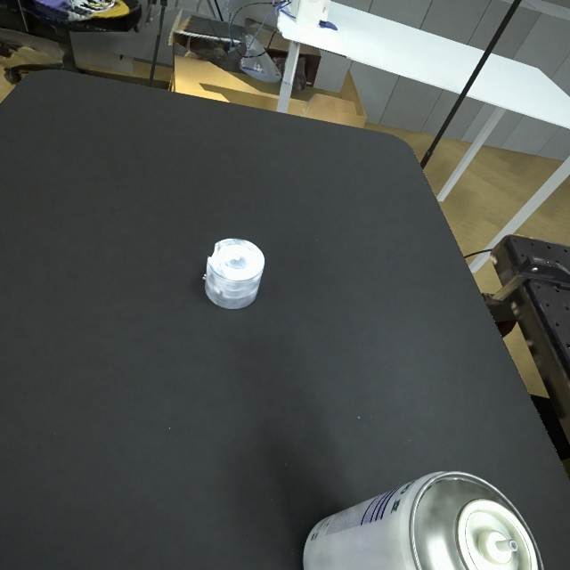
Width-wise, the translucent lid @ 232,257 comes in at 5.5 cm.
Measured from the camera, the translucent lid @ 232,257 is 37.4 cm away.
